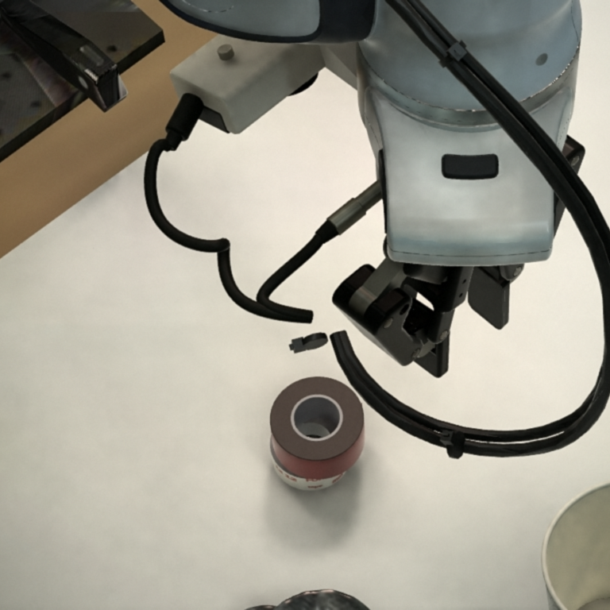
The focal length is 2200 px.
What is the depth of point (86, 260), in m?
1.34
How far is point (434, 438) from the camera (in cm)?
85.7
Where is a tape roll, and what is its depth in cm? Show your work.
Pixel: (344, 445)
Opposite edges: (314, 376), (320, 479)
Size in pixels = sqrt((320 - 314)^2 + (479 - 376)^2) = 103 px
True size ≈ 5.8 cm
Distance = focal length * true size / size in pixels = 2200 * 5.8 / 103 = 123.9 cm
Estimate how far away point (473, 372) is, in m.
1.29
